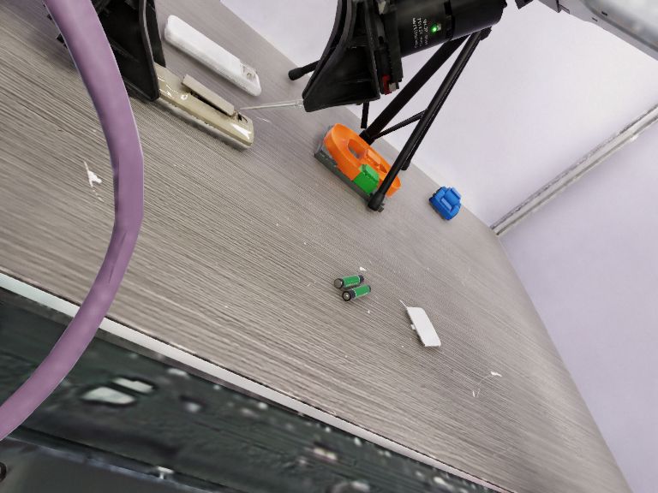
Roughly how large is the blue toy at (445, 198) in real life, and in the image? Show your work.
Actual size: about 5.9 cm
Edge pixels: (437, 190), (458, 211)
Apparent size = sqrt((458 - 437)^2 + (211 - 190)^2) = 30 px
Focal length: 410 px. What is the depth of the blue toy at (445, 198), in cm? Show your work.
Distance from the camera = focal length * actual size / apparent size = 410 * 5.9 / 30 = 80.6 cm
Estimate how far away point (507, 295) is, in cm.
78.4
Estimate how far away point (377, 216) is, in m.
0.598
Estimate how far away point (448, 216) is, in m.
0.807
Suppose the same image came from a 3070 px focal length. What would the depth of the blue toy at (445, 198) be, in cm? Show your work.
Distance from the camera = focal length * actual size / apparent size = 3070 * 5.9 / 30 = 603.8 cm
